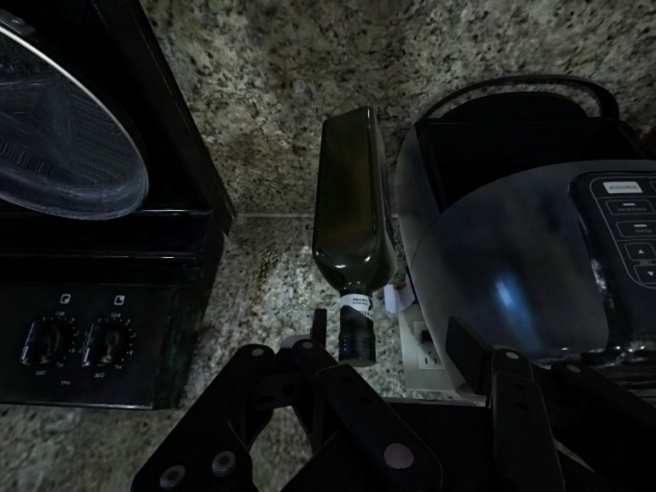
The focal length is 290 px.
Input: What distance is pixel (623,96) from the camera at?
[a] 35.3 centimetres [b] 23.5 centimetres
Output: a
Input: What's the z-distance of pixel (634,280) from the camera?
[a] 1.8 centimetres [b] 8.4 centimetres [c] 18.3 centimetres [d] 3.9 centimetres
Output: c
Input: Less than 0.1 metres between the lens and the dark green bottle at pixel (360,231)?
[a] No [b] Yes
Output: a
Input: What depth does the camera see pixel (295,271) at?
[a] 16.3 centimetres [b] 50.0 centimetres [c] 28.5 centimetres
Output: b
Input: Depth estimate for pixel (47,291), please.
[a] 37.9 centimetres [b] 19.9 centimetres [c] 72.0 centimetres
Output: a
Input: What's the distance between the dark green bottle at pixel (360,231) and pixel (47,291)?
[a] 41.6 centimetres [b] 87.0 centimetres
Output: a
